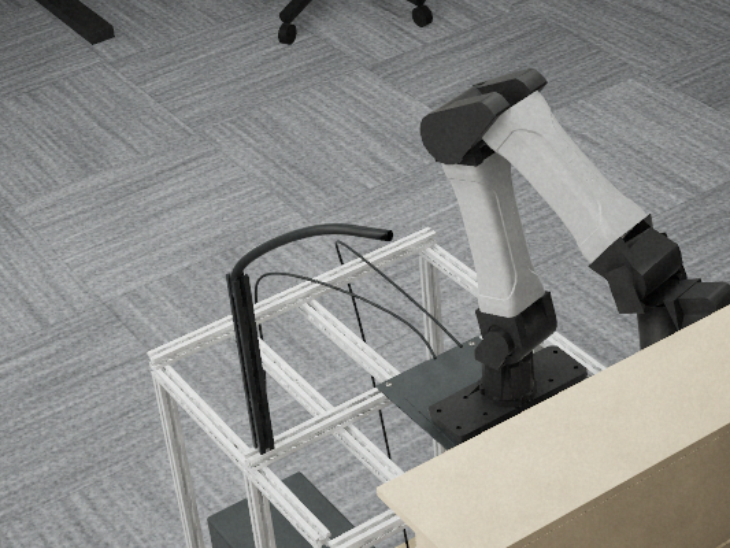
camera-to-point [456, 366] distance - 2.02 meters
distance from camera to point [317, 243] - 3.45 meters
deeper object, point [707, 370] vs point [329, 365] - point [329, 365]
depth reading for point [273, 208] - 3.58 meters
point [188, 247]–point [329, 365] distance - 0.55 meters
